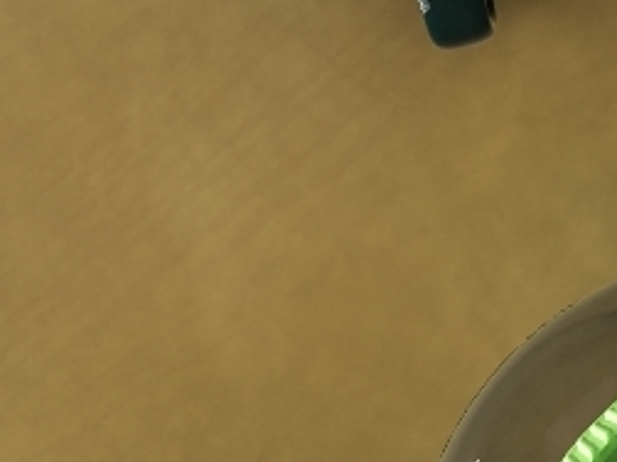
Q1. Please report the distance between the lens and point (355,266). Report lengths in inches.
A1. The camera is separated from point (355,266) by 23.5 inches.

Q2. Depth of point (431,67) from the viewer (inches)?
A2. The camera is separated from point (431,67) by 22.4 inches.

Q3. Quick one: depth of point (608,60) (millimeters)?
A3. From where the picture was taken, point (608,60) is about 556 millimeters away.

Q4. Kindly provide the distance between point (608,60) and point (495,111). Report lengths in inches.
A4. Straight-line distance, point (608,60) to point (495,111): 2.0 inches.

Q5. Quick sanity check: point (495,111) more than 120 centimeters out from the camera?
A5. no

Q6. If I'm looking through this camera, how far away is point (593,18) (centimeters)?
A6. Point (593,18) sits 55.3 centimeters from the camera.

